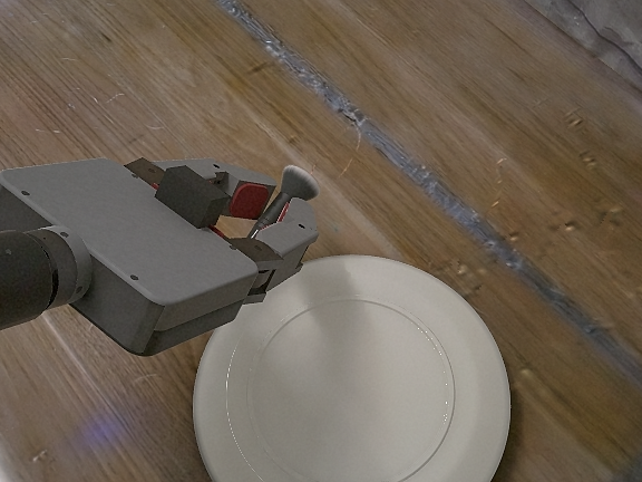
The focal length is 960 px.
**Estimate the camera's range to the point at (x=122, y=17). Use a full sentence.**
The point at (x=122, y=17) is at a depth of 1046 mm.

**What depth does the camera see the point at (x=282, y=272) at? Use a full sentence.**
The point at (x=282, y=272) is at a depth of 704 mm.

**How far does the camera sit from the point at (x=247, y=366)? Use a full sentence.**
From where the picture was taken, the point at (x=247, y=366) is about 796 mm away.

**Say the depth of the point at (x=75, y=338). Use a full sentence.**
The camera depth at the point at (x=75, y=338) is 833 mm.

